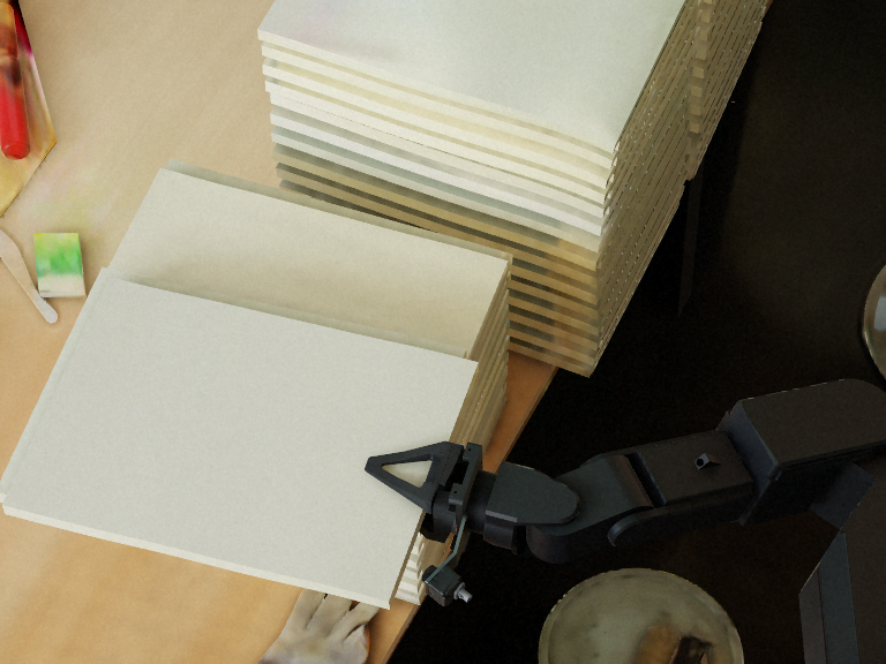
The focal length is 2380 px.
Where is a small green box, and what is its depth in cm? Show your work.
Position in the image: (60, 278)
Opposite edges: (37, 267), (81, 262)
Size in pixels = √((81 − 37)² + (267 − 262)²) = 44 px
Real size ≈ 5.2 cm
Distance from the camera = focal length × real size / size in pixels = 2380 × 5.2 / 44 = 281.3 cm
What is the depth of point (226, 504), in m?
2.17
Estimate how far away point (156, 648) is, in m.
2.50
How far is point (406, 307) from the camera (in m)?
2.35
